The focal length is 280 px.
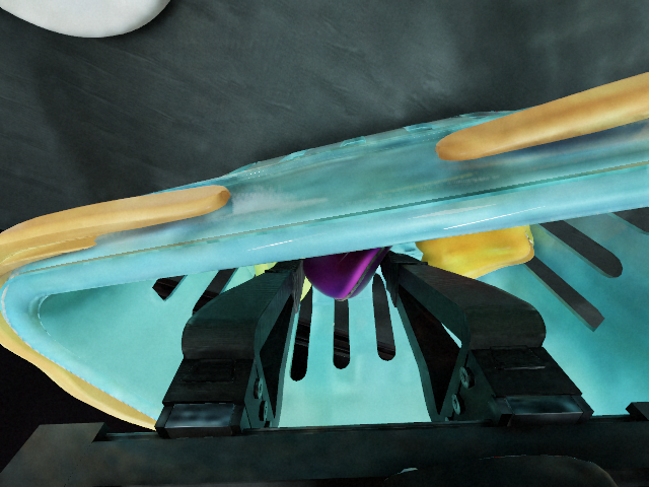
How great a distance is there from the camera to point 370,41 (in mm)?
137

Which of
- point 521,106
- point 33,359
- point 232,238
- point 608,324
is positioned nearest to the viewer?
point 232,238

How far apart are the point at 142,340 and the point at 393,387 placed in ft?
0.490

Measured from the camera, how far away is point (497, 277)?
0.197m

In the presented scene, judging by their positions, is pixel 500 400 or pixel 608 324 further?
pixel 608 324

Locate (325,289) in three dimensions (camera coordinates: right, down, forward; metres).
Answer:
(0.000, 0.022, 0.134)

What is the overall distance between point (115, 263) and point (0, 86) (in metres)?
0.200

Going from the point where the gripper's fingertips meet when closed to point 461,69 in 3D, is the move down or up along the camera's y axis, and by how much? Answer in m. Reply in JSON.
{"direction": "up", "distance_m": 0.098}

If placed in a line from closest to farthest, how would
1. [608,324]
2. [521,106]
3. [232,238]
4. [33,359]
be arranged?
[232,238], [33,359], [608,324], [521,106]

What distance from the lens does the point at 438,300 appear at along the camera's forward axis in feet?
0.283

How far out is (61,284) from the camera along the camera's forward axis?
0.068m

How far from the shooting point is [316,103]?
0.518 ft

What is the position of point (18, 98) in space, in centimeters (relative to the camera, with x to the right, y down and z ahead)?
(-18.5, -8.7, 16.6)

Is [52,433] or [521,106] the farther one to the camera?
[521,106]

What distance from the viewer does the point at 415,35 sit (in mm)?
135

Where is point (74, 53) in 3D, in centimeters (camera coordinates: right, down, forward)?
(-13.5, -10.3, 14.9)

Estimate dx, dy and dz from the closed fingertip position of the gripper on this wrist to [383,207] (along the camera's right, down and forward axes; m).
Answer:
(0.001, -0.014, -0.099)

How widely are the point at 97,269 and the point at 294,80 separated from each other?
0.134 m

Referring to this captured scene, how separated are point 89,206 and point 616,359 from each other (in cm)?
21.6

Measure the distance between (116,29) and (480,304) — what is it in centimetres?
19.3

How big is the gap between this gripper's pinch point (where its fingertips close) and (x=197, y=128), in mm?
121

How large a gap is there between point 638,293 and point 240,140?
21.1 centimetres

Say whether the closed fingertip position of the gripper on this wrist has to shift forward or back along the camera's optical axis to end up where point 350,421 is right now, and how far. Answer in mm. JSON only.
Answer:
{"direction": "forward", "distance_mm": 27}

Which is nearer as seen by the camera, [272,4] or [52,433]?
[52,433]

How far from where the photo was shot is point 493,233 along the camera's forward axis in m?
0.150

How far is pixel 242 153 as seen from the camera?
0.180 m

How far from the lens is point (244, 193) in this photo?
6.5 cm
